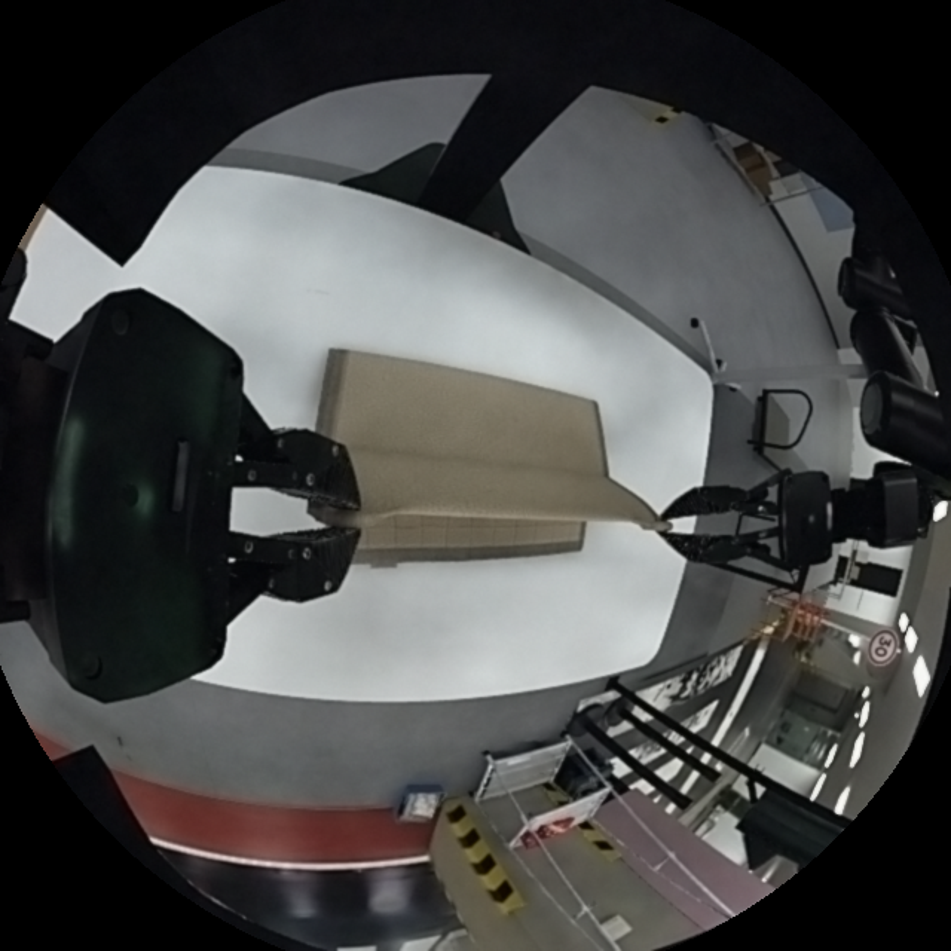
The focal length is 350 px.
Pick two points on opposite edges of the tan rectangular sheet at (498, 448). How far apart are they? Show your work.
Real size ≈ 21.0 cm
Edge pixels: (481, 560), (509, 379)
Apparent size = sqrt((509 - 481)^2 + (560 - 379)^2) = 183 px
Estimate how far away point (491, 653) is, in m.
0.424
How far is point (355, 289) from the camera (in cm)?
31.9
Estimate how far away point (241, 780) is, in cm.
93.0
